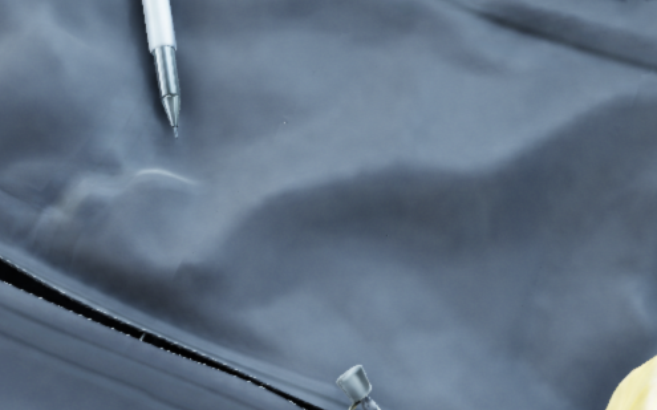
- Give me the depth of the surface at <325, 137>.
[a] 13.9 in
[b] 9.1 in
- [a]
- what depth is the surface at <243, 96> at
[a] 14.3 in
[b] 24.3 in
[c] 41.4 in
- [a]
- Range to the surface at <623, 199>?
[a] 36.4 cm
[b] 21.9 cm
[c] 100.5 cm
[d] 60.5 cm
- [a]
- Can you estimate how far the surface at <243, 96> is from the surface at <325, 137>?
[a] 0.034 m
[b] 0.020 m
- [a]
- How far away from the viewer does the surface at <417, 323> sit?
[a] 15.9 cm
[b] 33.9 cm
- [b]
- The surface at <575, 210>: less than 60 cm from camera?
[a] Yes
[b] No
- [a]
